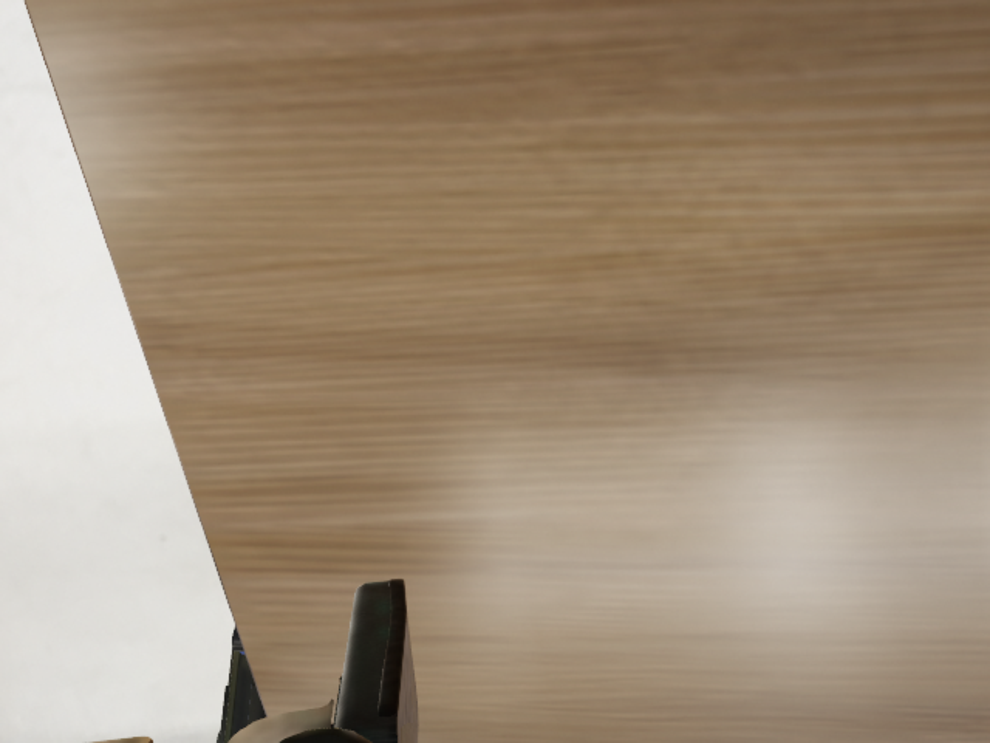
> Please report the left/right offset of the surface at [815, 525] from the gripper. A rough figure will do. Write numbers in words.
three inches to the right
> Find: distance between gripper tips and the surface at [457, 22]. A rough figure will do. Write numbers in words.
six inches
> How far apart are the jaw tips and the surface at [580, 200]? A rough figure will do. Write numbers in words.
six inches
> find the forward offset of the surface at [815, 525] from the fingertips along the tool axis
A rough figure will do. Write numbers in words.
seven inches
